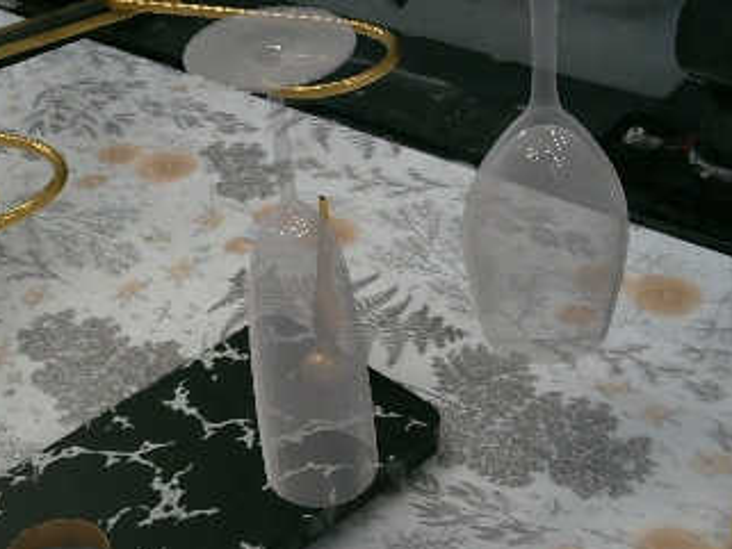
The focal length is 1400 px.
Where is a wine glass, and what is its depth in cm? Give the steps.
Pixel: (523, 281)
Opposite edges: (472, 182), (620, 182)
Apparent size = 620 - 472 = 148 px
Physical size ≈ 6.6 cm
Depth = focal length * physical size / apparent size = 1400 * 6.6 / 148 = 62.4 cm
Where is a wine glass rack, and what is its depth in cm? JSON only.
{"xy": [217, 525], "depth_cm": 69.2}
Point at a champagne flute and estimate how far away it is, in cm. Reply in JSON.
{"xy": [304, 267], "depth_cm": 55.1}
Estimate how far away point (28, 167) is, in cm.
100.6
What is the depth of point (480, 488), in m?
0.721
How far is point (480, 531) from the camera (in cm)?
69.9
